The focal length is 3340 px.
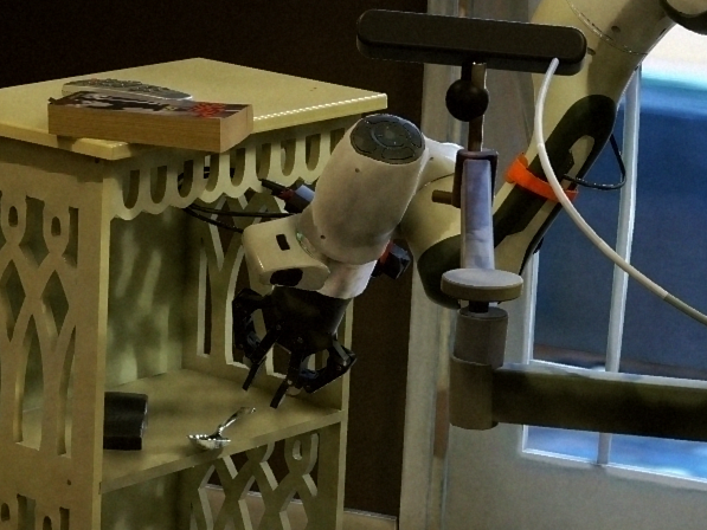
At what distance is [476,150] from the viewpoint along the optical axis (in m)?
2.520

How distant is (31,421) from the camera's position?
134.68 inches

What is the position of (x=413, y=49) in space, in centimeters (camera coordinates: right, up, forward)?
(4.5, 16.2, 250.3)

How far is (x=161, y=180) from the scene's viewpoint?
3.232 meters

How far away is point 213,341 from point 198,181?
38.6 cm

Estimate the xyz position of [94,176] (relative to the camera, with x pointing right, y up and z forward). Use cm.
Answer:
(-24.5, 8.3, 316.2)

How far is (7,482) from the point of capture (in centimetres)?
329.9

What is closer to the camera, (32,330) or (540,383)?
(540,383)

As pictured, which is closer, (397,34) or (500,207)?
(397,34)

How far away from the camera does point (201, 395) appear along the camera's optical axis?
3548 mm

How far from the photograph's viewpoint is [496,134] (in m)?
5.257

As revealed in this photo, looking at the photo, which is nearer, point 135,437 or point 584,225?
point 584,225

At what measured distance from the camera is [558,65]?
2505 mm

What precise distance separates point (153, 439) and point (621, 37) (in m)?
0.666

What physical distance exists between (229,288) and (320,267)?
15.89 inches

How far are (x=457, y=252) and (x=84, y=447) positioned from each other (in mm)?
413

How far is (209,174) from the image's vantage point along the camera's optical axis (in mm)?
3336

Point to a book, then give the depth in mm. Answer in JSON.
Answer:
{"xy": [223, 125], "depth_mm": 3117}
